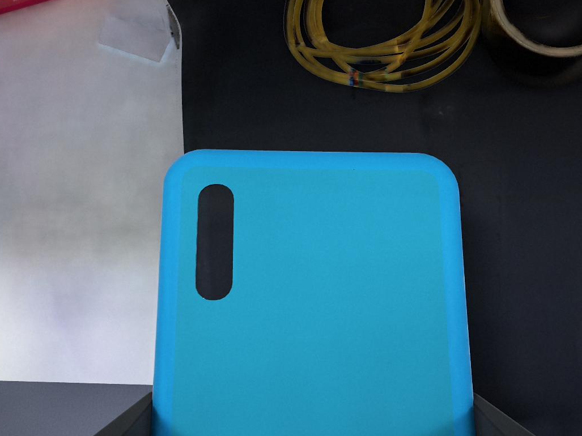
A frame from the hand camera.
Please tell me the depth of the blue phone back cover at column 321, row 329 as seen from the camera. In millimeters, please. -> approximately 96 millimeters
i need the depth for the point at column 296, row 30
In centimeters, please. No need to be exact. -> approximately 17 centimeters
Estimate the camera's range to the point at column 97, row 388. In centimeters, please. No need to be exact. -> approximately 113 centimeters
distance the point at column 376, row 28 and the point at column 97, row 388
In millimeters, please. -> approximately 1224 millimeters
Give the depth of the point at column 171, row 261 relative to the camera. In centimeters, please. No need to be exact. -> approximately 10 centimeters
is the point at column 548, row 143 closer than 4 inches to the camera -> no
